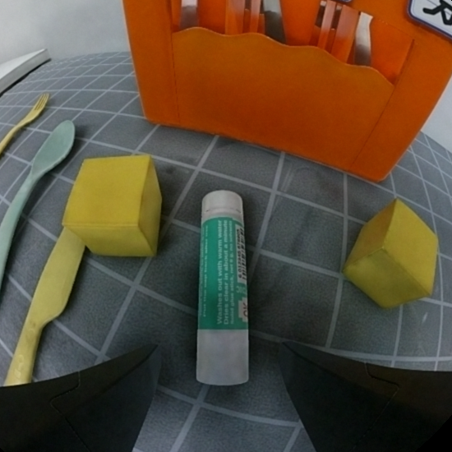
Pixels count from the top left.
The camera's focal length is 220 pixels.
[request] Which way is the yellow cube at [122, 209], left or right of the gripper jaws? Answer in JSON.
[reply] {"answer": "left"}
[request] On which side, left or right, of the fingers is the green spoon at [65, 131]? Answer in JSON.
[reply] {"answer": "left"}
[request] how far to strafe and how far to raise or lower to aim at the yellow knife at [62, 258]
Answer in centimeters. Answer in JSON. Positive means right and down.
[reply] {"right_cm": -8.1, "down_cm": -2.6}
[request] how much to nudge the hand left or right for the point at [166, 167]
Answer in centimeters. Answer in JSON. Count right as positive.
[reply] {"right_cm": -3.1}
